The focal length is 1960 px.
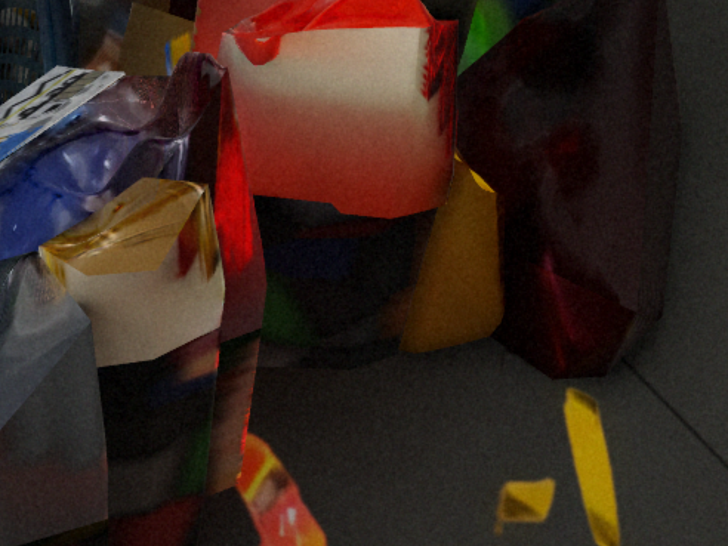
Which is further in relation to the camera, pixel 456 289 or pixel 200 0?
pixel 456 289

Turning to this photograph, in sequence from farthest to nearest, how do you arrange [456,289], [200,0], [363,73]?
1. [456,289]
2. [200,0]
3. [363,73]

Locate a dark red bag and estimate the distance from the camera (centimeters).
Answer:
(565, 176), 114.0 centimeters

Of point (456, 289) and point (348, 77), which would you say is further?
point (456, 289)

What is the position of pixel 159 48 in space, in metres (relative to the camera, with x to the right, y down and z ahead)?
(-0.109, -0.120, 1.063)

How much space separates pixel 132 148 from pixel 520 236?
339 millimetres

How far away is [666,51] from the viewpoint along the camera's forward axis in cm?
120.6

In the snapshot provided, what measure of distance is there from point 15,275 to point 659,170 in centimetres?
50.0

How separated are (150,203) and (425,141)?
0.179m

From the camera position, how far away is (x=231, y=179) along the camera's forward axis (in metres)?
0.884

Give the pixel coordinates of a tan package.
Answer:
(172,292)

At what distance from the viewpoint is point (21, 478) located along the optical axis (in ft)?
2.647

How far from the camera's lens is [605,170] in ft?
3.749

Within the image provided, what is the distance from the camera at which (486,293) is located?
3.731 ft

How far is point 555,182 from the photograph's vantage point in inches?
44.81

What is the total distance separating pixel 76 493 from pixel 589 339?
1.322 feet

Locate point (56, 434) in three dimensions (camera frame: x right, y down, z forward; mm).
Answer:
(-124, 65, 796)

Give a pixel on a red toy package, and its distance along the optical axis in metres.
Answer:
(323, 42), 0.882 metres

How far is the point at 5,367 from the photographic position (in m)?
0.795

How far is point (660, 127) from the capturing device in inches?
46.79
